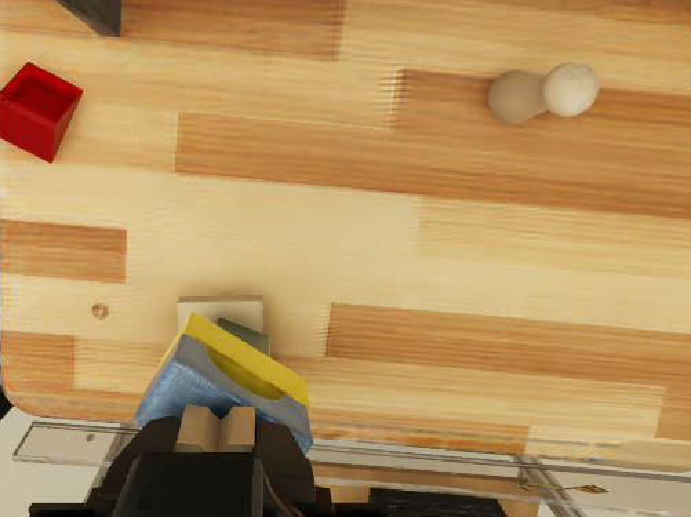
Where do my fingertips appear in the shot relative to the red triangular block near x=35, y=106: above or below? Below
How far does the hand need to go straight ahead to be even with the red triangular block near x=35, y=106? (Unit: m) 0.096 m
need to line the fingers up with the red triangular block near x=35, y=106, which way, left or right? Left
